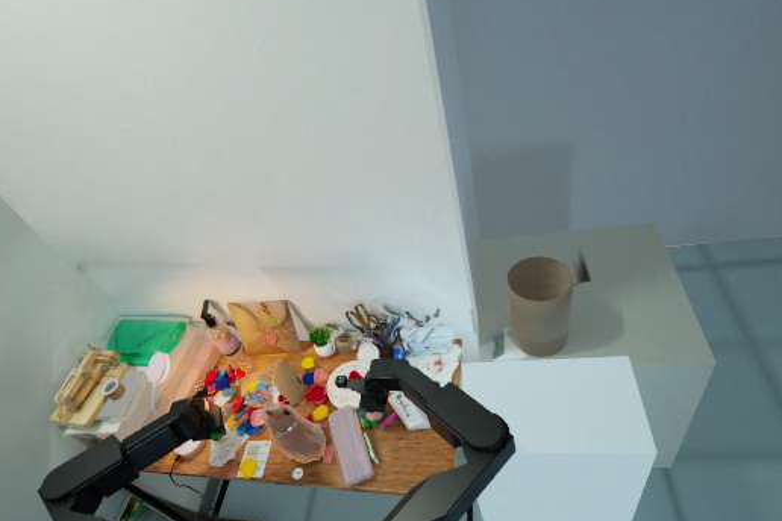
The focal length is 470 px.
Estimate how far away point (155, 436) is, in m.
1.123
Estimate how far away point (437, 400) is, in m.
0.998
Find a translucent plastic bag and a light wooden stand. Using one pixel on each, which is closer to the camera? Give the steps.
Translucent plastic bag: at (306, 449), depth ≈ 121.0 cm
Light wooden stand: at (87, 399), depth ≈ 137.8 cm
Comparison: 121.0 < 137.8
Answer: translucent plastic bag
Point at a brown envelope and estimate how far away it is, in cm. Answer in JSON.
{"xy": [272, 315], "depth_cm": 146.6}
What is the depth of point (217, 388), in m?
1.491
